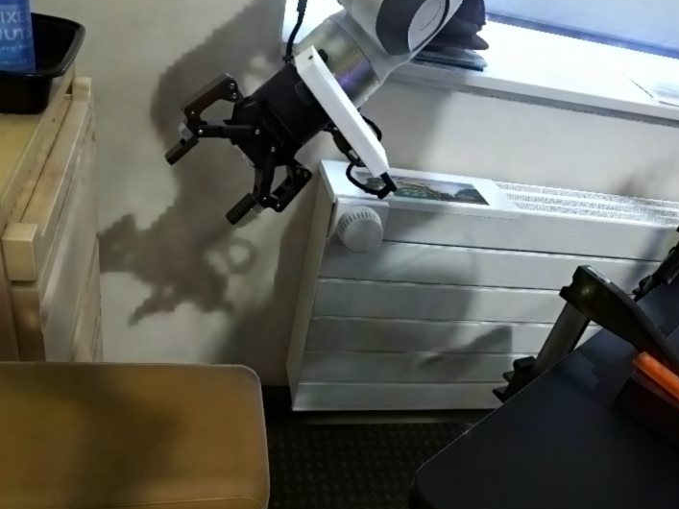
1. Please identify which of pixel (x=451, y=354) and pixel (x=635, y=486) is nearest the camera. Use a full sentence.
Measured from the camera, the closer of pixel (x=451, y=354) and pixel (x=635, y=486) is pixel (x=635, y=486).
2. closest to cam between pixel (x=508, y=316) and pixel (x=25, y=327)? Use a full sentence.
Pixel (x=508, y=316) and pixel (x=25, y=327) differ in depth, and the closer of them is pixel (x=25, y=327).
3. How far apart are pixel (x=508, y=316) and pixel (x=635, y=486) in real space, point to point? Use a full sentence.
The distance from pixel (x=508, y=316) to pixel (x=635, y=486) is 75.4 centimeters.
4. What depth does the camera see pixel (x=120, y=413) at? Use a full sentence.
Measured from the camera, pixel (x=120, y=413) is 31.1 centimeters away.
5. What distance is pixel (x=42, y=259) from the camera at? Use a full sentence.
Pixel (x=42, y=259) sits 44.7 centimeters from the camera.
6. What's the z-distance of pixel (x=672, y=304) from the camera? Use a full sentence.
In camera coordinates, pixel (x=672, y=304) has a depth of 45.6 centimeters.
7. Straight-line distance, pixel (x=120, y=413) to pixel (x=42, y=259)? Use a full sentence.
Taking depth into account, pixel (x=120, y=413) and pixel (x=42, y=259) are 19.2 centimeters apart.
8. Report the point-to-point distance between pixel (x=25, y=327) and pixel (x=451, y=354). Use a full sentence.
Measured in 3D, the distance from pixel (x=25, y=327) to pixel (x=451, y=354) is 75.9 centimeters.
